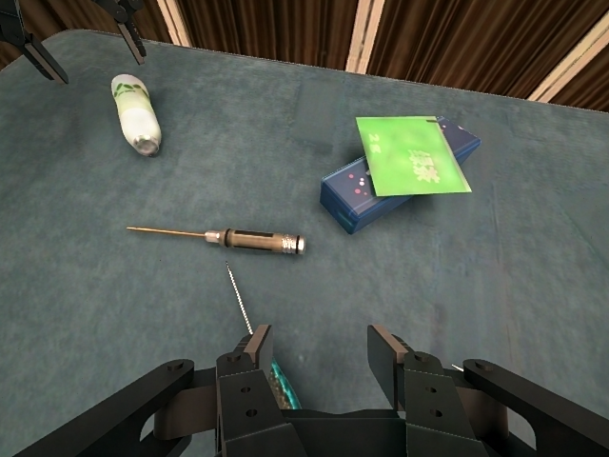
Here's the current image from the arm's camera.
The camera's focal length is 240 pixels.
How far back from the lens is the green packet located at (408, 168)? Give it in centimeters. 21.9
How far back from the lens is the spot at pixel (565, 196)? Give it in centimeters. 26.1
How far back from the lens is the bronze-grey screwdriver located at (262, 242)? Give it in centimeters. 21.9
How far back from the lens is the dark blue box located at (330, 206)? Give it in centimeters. 23.7
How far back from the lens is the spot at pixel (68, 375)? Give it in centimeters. 18.7
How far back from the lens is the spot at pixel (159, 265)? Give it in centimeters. 22.5
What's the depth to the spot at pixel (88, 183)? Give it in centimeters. 26.6
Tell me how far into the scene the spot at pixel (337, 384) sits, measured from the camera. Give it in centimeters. 18.5
